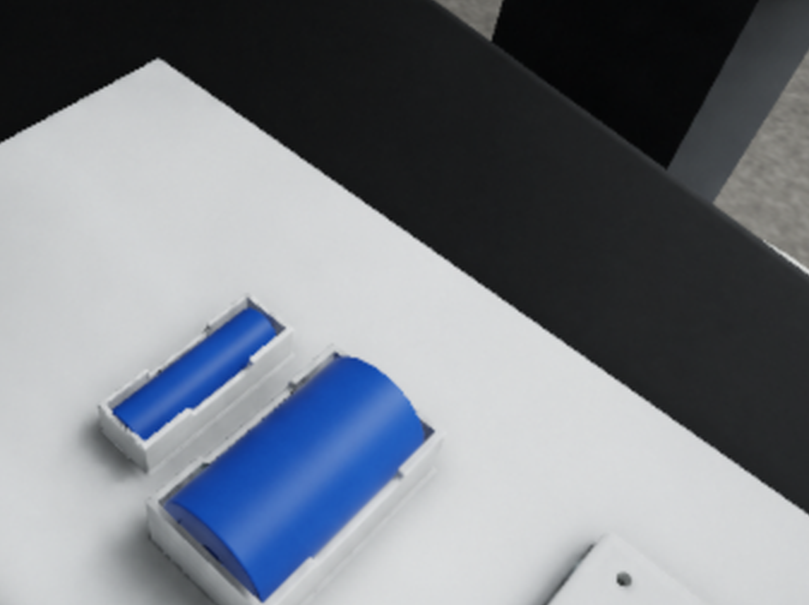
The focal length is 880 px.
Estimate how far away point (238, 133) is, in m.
0.309
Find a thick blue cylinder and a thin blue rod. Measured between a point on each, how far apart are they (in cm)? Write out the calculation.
Thick blue cylinder: pixel (282, 483), depth ≈ 19.5 cm
Thin blue rod: pixel (188, 373), depth ≈ 23.1 cm
Difference across the image ≈ 3.5 cm
Depth difference = 23.1 - 19.5 = 3.6 cm
Total distance = √(difference across the image² + depth difference²) = √(3.5² + 3.6²) = 5.0 cm
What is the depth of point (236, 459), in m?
0.200
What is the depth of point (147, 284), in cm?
26.6
